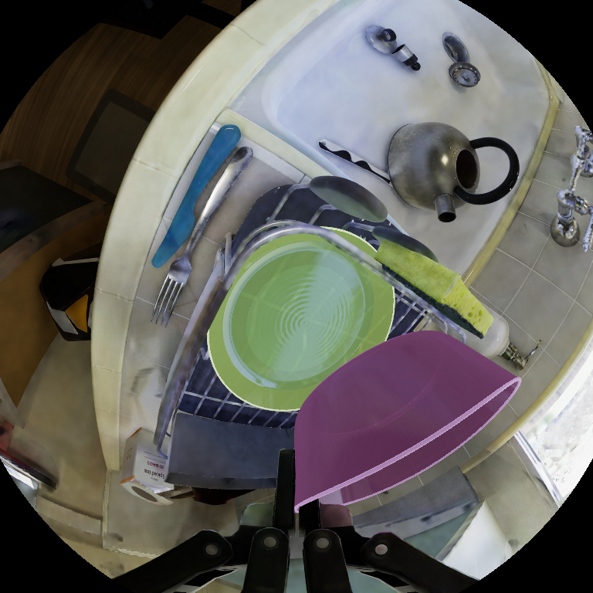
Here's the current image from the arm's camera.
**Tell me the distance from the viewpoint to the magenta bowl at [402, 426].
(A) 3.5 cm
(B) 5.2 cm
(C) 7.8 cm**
(B) 5.2 cm

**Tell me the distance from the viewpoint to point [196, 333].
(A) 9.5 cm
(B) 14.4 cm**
(B) 14.4 cm

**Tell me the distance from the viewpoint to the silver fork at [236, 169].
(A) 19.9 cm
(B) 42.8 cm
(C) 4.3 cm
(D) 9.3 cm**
(A) 19.9 cm

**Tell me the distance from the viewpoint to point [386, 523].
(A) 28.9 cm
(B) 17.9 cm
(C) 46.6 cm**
(A) 28.9 cm

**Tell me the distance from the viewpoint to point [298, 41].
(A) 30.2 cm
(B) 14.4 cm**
(B) 14.4 cm

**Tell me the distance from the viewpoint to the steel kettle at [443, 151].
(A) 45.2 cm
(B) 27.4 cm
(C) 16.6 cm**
(B) 27.4 cm

